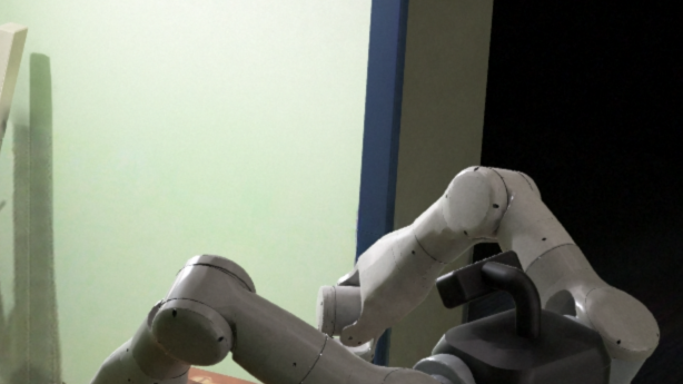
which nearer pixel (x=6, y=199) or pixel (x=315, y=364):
pixel (x=315, y=364)
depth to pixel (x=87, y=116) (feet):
16.5
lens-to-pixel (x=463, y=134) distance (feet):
15.6
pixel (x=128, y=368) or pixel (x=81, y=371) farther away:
pixel (x=81, y=371)
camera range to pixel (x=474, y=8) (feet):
15.3
